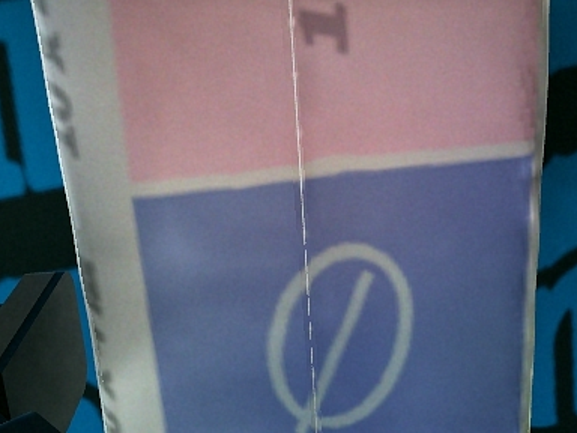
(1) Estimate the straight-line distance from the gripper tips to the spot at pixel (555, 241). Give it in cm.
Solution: 5.9 centimeters.
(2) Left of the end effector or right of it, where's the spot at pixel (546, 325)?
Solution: Right.
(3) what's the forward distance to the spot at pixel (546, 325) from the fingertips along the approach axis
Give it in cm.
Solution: 3.2 centimeters.
